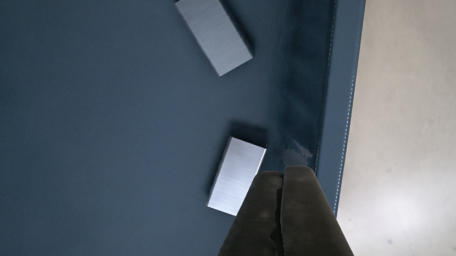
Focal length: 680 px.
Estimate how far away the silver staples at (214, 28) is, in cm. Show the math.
Actual size ≈ 1.4 cm
Edge pixels: (196, 40), (234, 17)
Size in pixels = √((234 − 196)² + (40 − 17)²) = 44 px
Distance = focal length × actual size ÷ size in pixels = 680 × 1.4 ÷ 44 = 21.6 cm
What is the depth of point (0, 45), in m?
0.212
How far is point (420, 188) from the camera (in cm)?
23.5
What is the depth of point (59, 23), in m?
0.210
